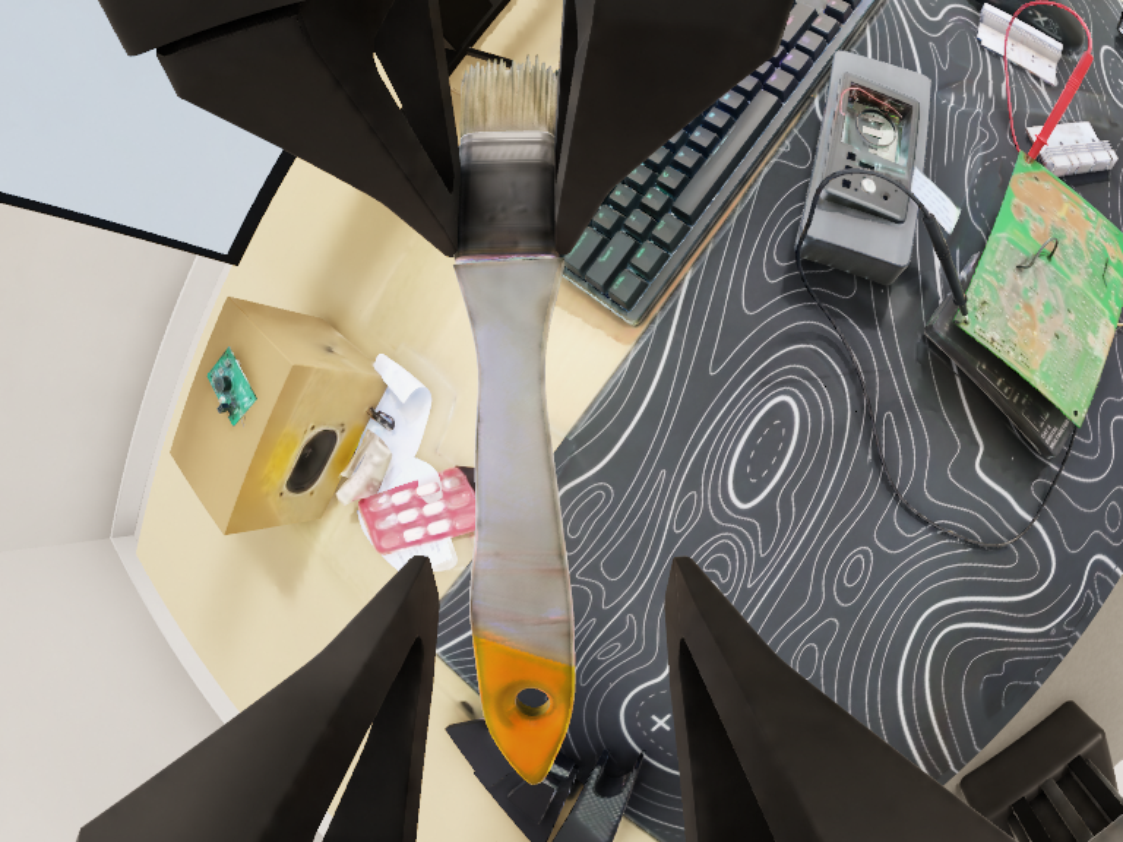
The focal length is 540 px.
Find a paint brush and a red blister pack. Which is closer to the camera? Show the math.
Paint brush: pixel (509, 513), depth: about 10.8 cm
Red blister pack: pixel (392, 521), depth: about 41.5 cm
Depths: 10.8 < 41.5
Answer: paint brush
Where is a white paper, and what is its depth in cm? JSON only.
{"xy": [407, 415], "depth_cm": 41.9}
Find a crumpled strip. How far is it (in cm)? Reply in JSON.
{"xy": [361, 487], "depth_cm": 41.0}
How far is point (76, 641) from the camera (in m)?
0.78
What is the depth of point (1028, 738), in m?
0.34
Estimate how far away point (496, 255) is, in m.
0.11
